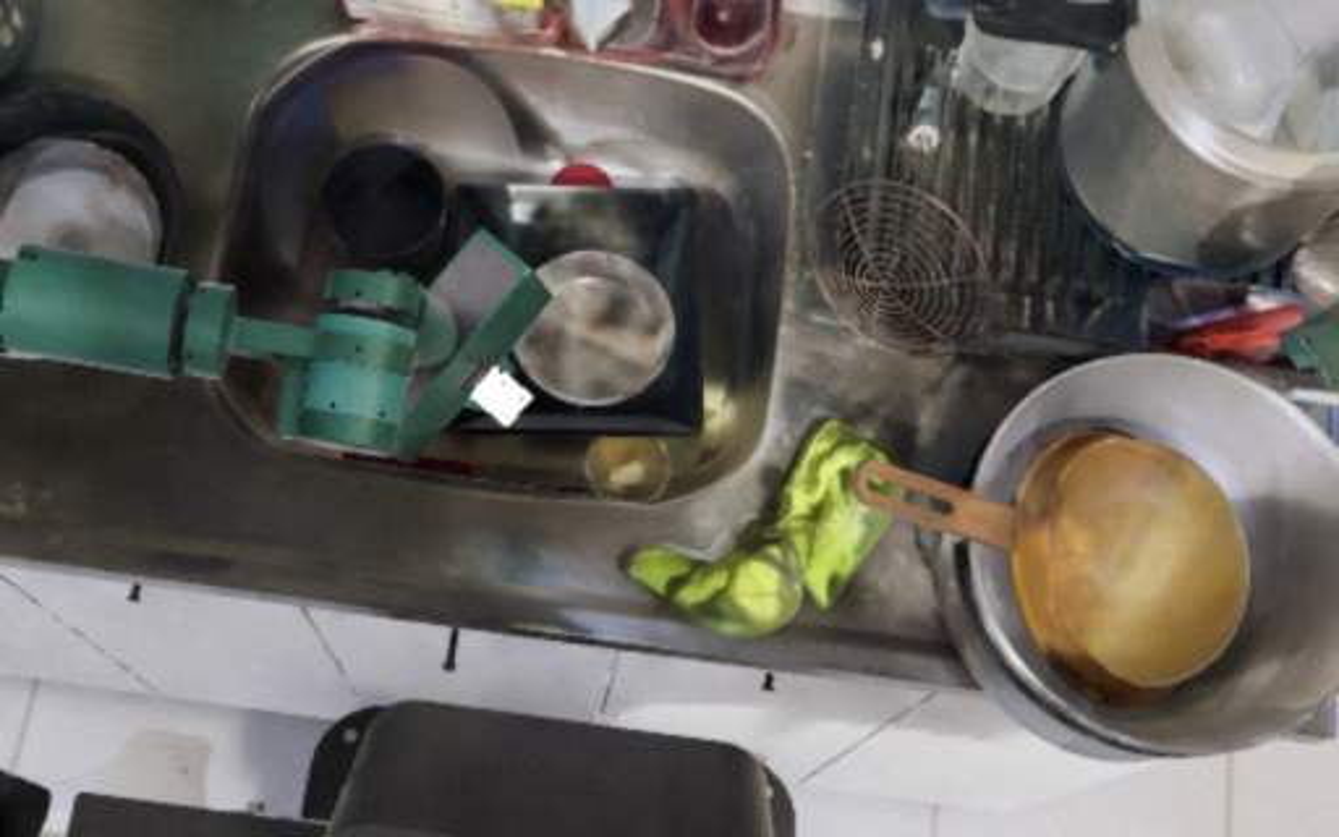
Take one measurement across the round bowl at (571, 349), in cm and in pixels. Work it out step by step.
Real span ≈ 12.0 cm
Edge pixels: (575, 402), (621, 256)
Span in the image = √((621 - 575)² + (402 - 256)²) = 153 px
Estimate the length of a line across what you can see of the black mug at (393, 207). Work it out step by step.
Real span ≈ 9.9 cm
Edge pixels: (319, 207), (447, 207)
Span in the image = 447 - 319 = 128 px
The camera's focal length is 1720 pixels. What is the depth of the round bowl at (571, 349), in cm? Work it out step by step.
Distance = focal length · real span / span in the image = 1720 · 12.0 / 153 = 134.9 cm
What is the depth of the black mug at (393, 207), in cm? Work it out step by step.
Distance = focal length · real span / span in the image = 1720 · 9.9 / 128 = 133.0 cm
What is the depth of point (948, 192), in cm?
127.4
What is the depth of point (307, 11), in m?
1.285
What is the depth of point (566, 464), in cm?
133.0
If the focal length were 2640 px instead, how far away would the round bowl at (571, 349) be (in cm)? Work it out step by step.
Distance = focal length · real span / span in the image = 2640 · 12.0 / 153 = 207.1 cm
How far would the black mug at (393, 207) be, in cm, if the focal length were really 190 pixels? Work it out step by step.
Distance = focal length · real span / span in the image = 190 · 9.9 / 128 = 14.7 cm
